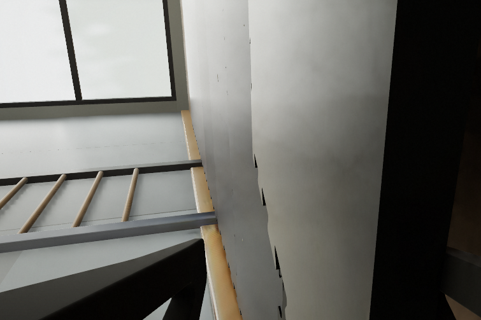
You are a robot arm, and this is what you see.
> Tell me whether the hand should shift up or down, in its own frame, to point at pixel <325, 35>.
up
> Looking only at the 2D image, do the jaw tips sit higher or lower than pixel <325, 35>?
lower
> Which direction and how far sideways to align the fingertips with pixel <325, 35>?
0.005 m right
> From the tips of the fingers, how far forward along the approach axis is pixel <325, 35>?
0.025 m
